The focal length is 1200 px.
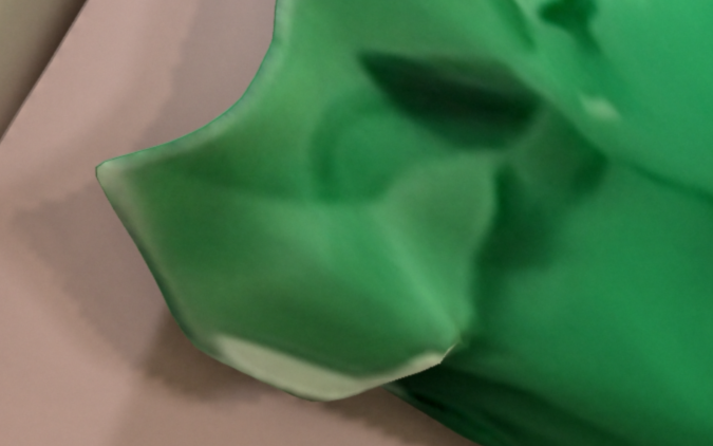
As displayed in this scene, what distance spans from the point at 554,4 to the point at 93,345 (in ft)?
0.61

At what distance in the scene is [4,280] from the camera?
16.20 inches

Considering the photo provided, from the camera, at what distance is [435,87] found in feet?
1.18

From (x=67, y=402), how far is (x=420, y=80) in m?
0.16

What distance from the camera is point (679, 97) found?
364 millimetres

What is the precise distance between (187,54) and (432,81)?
12.1cm

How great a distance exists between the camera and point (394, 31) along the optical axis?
368 millimetres

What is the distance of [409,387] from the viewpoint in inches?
13.64

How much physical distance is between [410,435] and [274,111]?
0.11 metres

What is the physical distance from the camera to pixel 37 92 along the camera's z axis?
0.44 metres

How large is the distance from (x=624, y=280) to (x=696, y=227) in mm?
27

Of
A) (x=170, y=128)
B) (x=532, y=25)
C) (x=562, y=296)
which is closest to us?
(x=562, y=296)

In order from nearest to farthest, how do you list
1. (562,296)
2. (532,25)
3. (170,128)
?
1. (562,296)
2. (532,25)
3. (170,128)

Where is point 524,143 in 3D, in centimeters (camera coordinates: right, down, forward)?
(4.9, -2.3, 34.9)

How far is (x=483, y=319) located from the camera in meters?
0.34

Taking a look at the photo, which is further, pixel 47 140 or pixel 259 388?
pixel 47 140

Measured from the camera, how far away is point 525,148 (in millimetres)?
349

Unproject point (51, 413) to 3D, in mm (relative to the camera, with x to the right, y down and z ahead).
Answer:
(-100, 62, 392)

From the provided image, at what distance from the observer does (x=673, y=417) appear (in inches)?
12.57

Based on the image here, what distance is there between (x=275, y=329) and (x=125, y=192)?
59 millimetres

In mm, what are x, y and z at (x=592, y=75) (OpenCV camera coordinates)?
(71, -44, 363)

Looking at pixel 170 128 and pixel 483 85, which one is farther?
pixel 170 128

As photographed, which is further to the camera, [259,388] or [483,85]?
[259,388]
